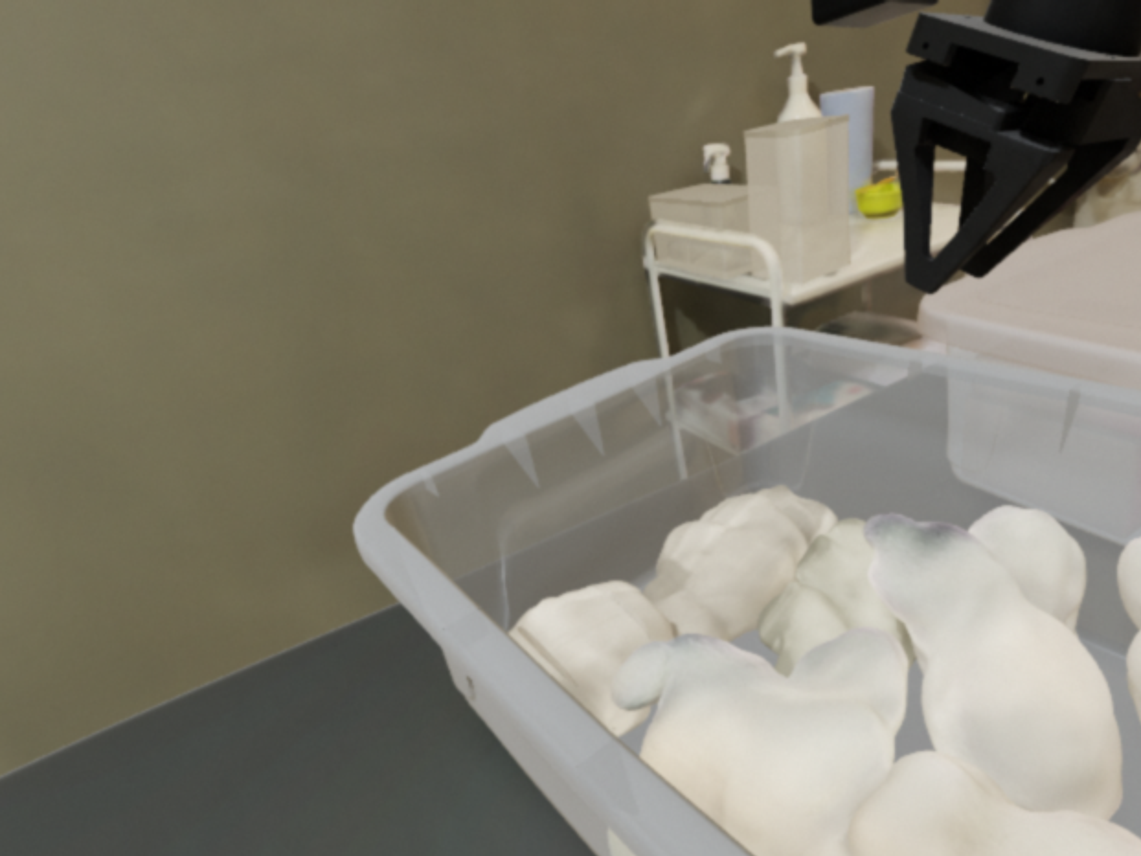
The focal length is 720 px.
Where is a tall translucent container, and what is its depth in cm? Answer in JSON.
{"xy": [785, 190], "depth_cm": 98.3}
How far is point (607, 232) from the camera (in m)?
1.24
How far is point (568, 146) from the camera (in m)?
1.16
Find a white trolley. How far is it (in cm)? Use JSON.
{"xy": [868, 248], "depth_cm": 113.3}
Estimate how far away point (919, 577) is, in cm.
26.6
